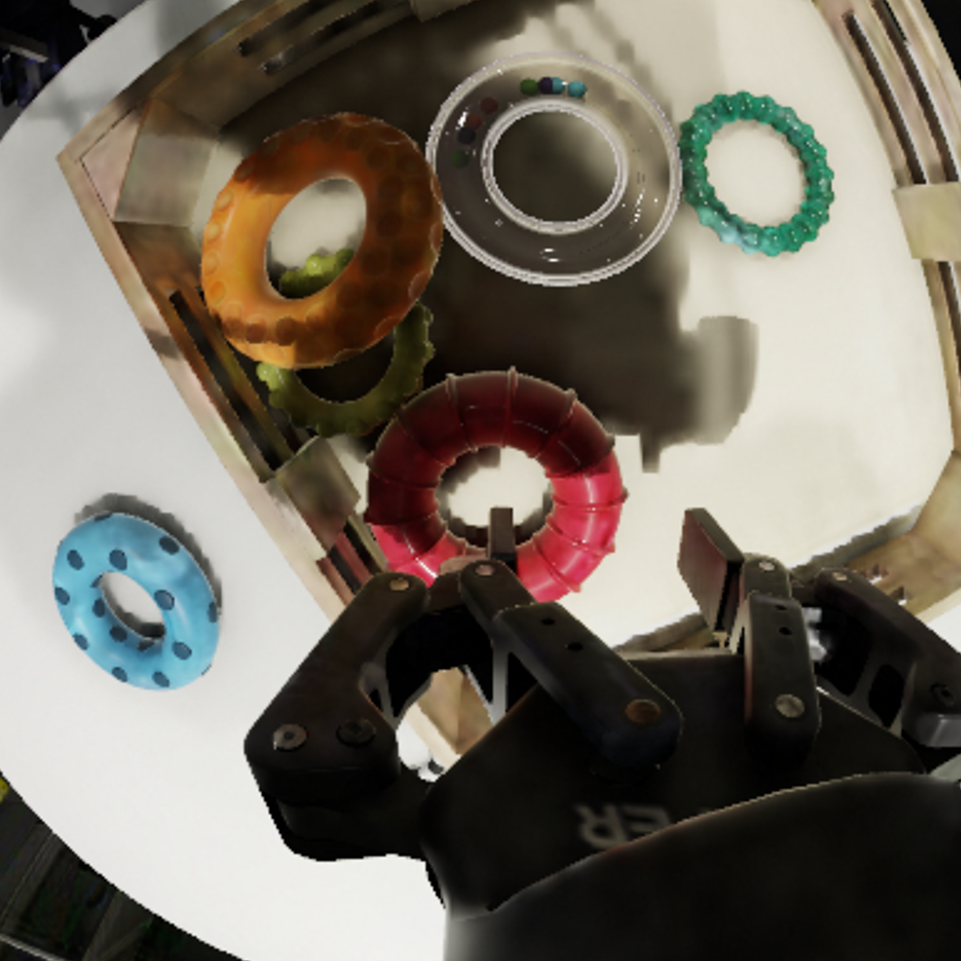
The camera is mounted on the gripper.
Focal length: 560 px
Q: The green ring seen at x=735, y=232: nearer than 9 inches to the end effector's fingertips?
A. No
B. Yes
A: B.
Q: Which of the red ring seen at x=506, y=407 and the lime green ring seen at x=419, y=352 sits nearer to my fingertips?
A. the lime green ring
B. the red ring
A: B.
Q: how far the clear ring seen at x=486, y=113 from gripper fingers
A. 2.5 inches
B. 5.4 inches
A: B.
Q: How far left or right should I steer the arm to line up with the orange ring seen at x=394, y=222?
A. 2.4 inches left
B. 2.4 inches right
A: A.
